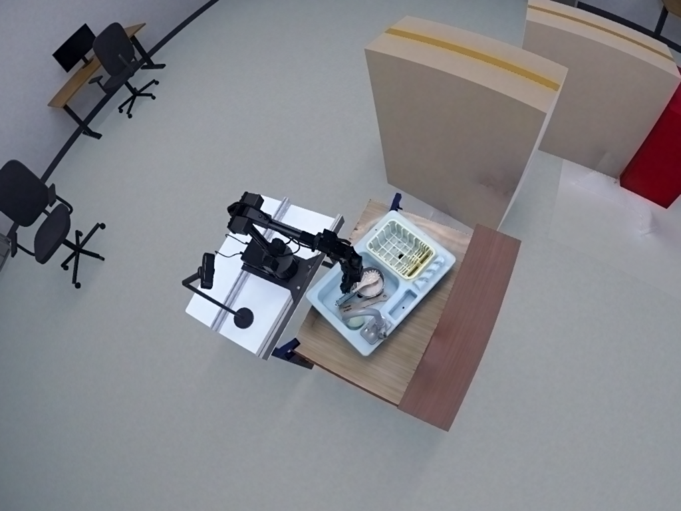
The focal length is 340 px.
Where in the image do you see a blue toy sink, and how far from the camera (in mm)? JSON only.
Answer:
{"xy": [359, 336], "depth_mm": 936}

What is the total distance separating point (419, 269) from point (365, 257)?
7.23 inches

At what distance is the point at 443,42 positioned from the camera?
46.46 inches

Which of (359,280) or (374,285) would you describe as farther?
(374,285)

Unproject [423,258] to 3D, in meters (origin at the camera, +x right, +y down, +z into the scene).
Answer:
(0.257, 0.009, 1.027)

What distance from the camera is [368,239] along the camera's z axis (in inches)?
41.56

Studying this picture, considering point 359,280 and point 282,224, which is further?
point 359,280

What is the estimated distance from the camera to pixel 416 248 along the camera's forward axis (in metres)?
1.067

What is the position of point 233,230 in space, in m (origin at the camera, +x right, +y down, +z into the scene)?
(-0.258, -0.060, 0.789)

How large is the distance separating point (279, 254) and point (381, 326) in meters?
0.401

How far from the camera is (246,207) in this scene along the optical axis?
2.608ft

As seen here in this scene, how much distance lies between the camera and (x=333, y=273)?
103.2cm

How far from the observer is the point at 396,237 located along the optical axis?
109.0 cm

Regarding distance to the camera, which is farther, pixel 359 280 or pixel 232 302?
pixel 232 302

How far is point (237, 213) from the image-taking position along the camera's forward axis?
2.598 feet

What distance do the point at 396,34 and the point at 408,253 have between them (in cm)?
97.9

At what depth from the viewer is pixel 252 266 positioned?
114.6 centimetres

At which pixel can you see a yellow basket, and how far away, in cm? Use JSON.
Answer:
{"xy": [411, 271], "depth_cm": 101.8}

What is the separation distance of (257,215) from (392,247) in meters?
0.471
